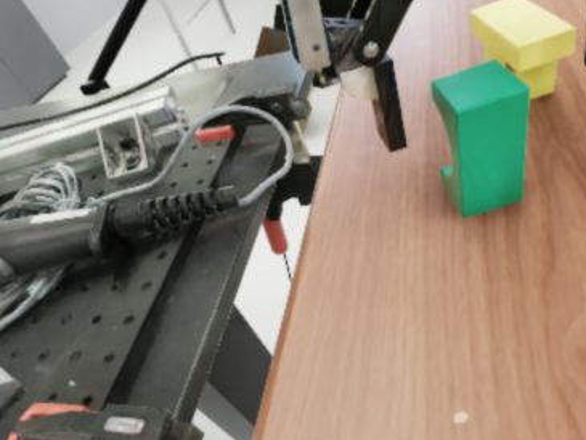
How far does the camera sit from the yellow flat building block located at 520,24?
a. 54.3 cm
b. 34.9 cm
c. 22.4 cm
c
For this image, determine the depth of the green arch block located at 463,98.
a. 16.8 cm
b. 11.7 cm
a
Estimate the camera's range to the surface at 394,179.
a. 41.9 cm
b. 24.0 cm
b
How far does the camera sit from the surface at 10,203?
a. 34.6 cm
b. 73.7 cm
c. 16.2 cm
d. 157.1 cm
a
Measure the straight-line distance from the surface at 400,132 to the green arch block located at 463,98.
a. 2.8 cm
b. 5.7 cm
a
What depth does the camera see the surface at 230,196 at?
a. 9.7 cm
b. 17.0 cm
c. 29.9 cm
c
